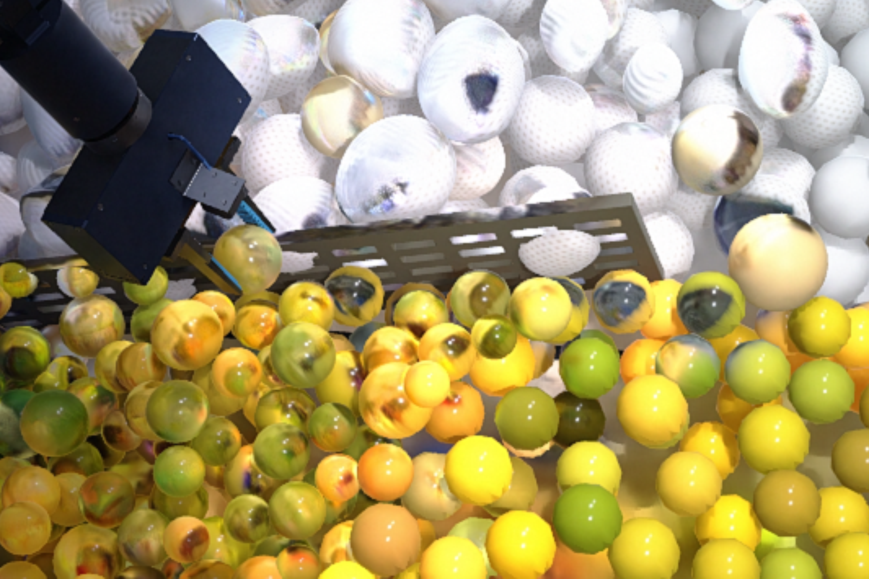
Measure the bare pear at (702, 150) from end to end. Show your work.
Real span ≈ 7.7 cm
Edge pixels: (670, 150), (762, 150)
Span in the image = 762 − 670 = 92 px
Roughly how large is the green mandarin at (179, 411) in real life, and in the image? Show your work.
Real span ≈ 5.2 cm
Edge pixels: (145, 411), (210, 411)
Span in the image = 210 − 145 = 65 px
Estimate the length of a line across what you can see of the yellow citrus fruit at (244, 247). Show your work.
Real span ≈ 5.1 cm
Edge pixels: (229, 229), (273, 282)
Span in the image = √((273 − 229)² + (282 − 229)²) = 69 px
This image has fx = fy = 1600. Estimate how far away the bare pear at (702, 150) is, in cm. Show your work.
Distance = focal length × real span / span in the image = 1600 × 7.7 / 92 = 133.9 cm
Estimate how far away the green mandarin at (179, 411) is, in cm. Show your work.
Distance = focal length × real span / span in the image = 1600 × 5.2 / 65 = 128.0 cm
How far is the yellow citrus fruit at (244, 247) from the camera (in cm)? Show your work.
Distance = focal length × real span / span in the image = 1600 × 5.1 / 69 = 118.3 cm
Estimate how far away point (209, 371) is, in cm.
135.9
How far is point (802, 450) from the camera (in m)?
1.29
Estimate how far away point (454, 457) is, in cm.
125.3
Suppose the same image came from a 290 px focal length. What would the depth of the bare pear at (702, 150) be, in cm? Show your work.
Distance = focal length × real span / span in the image = 290 × 7.7 / 92 = 24.3 cm
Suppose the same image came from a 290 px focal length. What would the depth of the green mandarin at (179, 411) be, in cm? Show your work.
Distance = focal length × real span / span in the image = 290 × 5.2 / 65 = 23.2 cm
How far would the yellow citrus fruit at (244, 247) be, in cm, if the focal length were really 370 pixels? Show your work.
Distance = focal length × real span / span in the image = 370 × 5.1 / 69 = 27.3 cm
